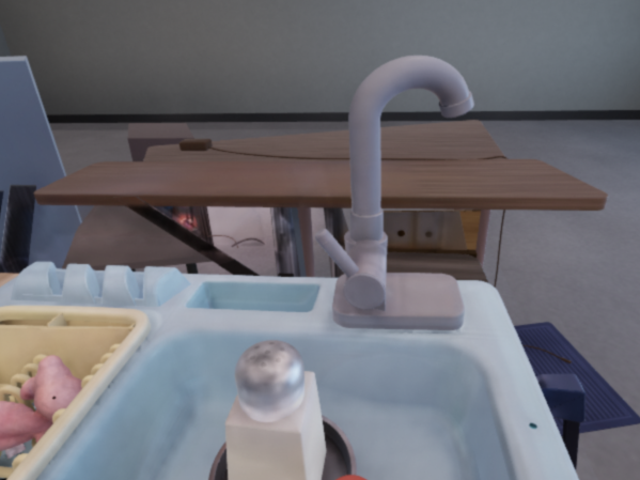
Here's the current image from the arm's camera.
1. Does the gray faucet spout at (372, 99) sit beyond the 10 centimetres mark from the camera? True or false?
True
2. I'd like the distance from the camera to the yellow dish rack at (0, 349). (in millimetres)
Close to 290 millimetres.
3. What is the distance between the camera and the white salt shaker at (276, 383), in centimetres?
Its depth is about 14.9 centimetres.
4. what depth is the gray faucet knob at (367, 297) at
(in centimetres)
It's about 23.7 centimetres away.
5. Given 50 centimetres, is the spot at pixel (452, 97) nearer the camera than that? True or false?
True
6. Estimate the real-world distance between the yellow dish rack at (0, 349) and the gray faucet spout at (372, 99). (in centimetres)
About 29.4 centimetres.
